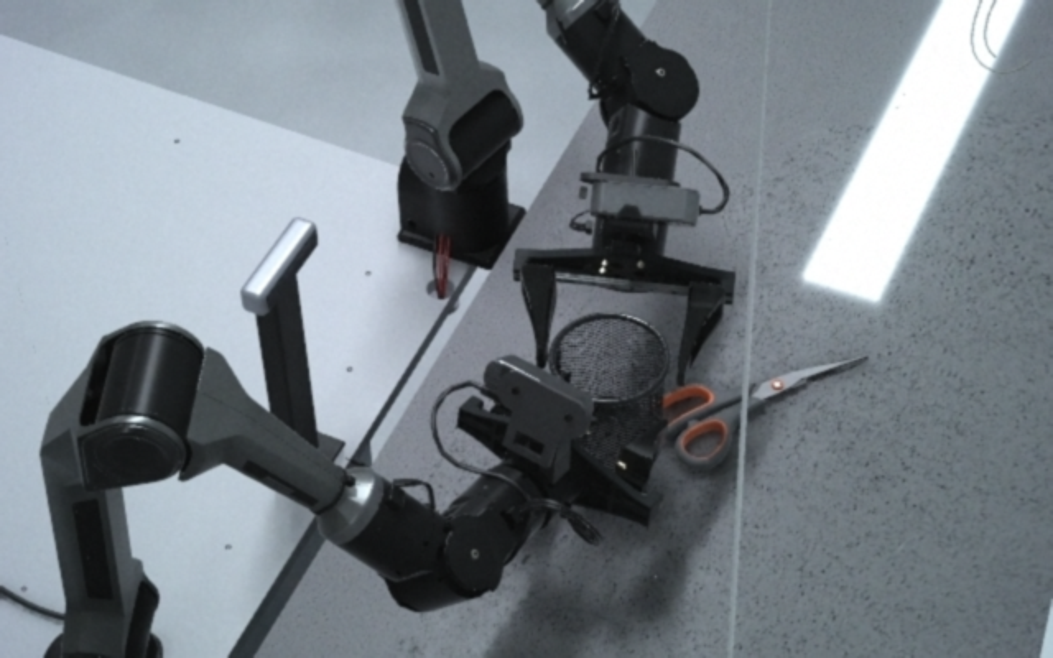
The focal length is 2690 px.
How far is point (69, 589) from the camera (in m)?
1.912
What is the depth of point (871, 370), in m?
2.179
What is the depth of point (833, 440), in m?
2.133
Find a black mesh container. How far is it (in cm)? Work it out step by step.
Location: (637, 420)
Opposite edges: (558, 332), (657, 422)
Size in the image = sqrt((657 - 558)**2 + (422 - 332)**2) = 134 px
True size ~ 10.0 cm
Distance = focal length * true size / size in the image = 2690 * 10.0 / 134 = 200.7 cm
